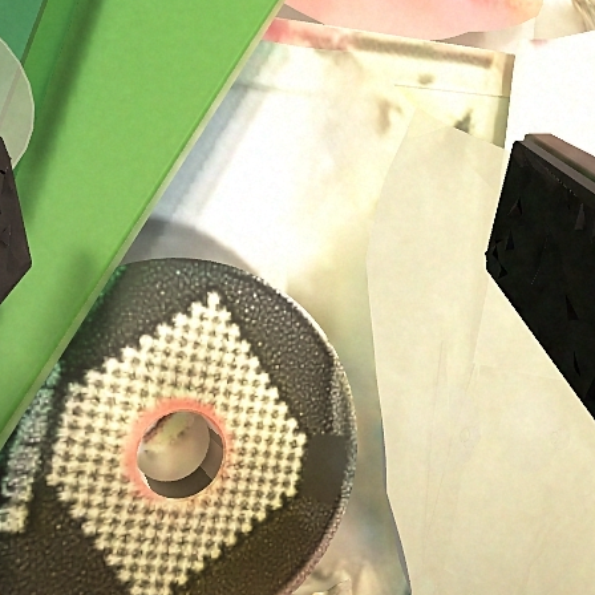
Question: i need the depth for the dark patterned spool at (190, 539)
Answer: 21.4 centimetres

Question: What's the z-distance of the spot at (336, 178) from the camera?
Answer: 27.3 centimetres

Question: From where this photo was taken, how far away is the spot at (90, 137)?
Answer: 17.6 centimetres

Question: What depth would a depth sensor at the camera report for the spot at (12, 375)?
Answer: 16.0 centimetres

